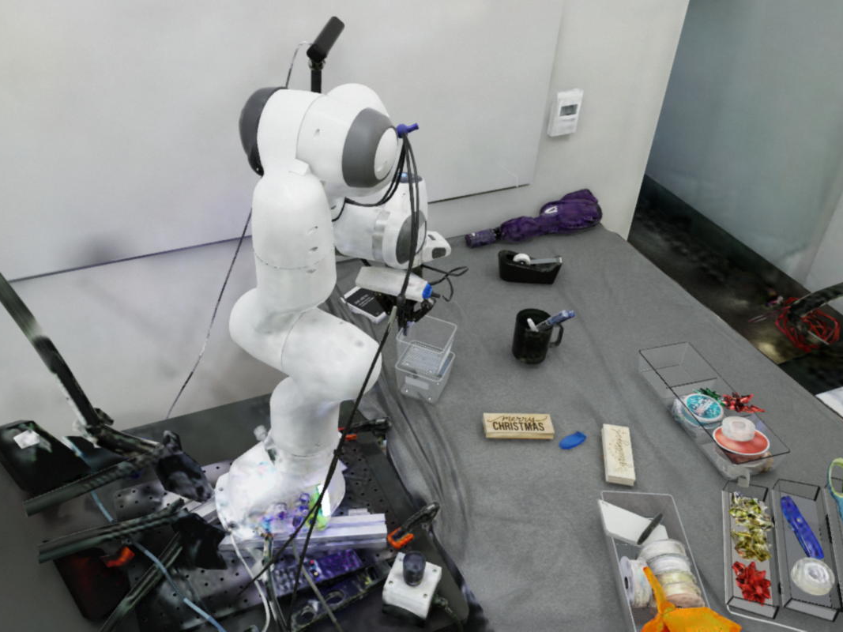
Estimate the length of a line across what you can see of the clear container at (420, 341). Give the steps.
Actual span ≈ 11.9 cm
Opposite edges: (414, 371), (432, 316)
Span in pixels = √((432 − 414)² + (371 − 316)²) = 58 px
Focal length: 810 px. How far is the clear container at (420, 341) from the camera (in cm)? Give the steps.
Distance from the camera = focal length × actual span / span in pixels = 810 × 11.9 / 58 = 166.2 cm
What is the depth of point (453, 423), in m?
1.65
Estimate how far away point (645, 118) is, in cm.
227.9
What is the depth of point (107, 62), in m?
1.60
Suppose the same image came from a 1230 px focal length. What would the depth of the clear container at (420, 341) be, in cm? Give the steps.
Distance from the camera = focal length × actual span / span in pixels = 1230 × 11.9 / 58 = 252.4 cm
